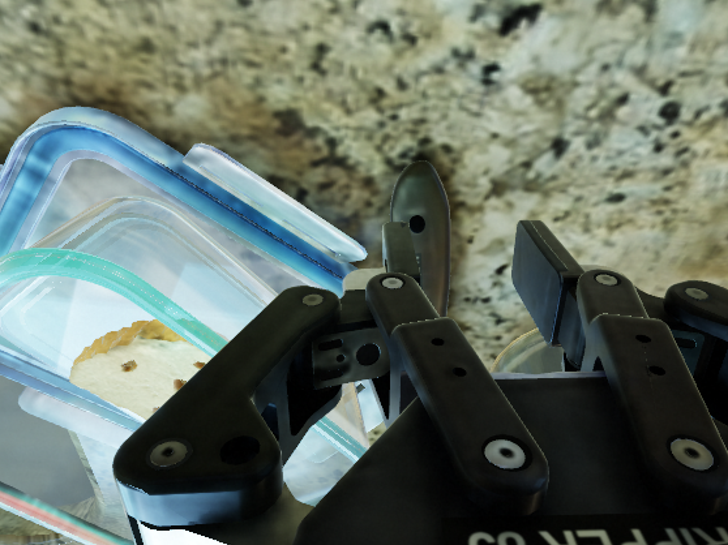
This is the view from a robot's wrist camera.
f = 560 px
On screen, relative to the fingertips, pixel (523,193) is higher.
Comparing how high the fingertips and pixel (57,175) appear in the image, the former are lower.
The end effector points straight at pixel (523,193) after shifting 3.3 cm to the right and 0.1 cm up.
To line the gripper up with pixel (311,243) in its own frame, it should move 5.0 cm to the left and 2.1 cm down.
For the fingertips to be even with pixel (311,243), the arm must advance 5.2 cm.
